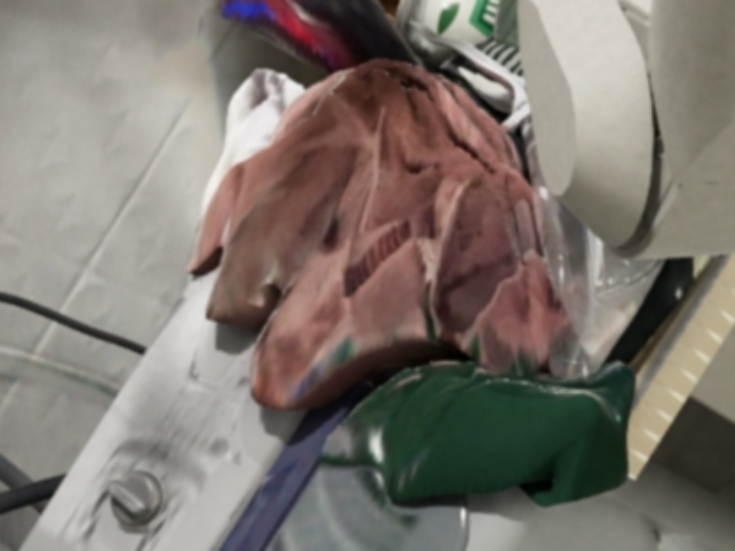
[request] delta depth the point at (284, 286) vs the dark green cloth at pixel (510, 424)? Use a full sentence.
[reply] The depth gap between the dark green cloth at pixel (510, 424) and the farther point at (284, 286) is 14.8 cm.
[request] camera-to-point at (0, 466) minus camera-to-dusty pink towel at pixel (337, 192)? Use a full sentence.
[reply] Relative to the dusty pink towel at pixel (337, 192), the point at (0, 466) is further back by 21.8 cm.
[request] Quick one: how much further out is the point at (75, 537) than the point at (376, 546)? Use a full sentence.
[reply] The camera's distance to the point at (75, 537) is greater than its distance to the point at (376, 546) by 15.0 cm.
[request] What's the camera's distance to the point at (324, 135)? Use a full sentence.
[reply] From the look of it, the point at (324, 135) is 105.4 cm from the camera.
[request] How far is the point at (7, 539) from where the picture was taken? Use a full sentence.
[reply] From the look of it, the point at (7, 539) is 137.0 cm from the camera.
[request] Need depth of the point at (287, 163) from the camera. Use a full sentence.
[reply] From where the picture was taken, the point at (287, 163) is about 107.1 cm away.
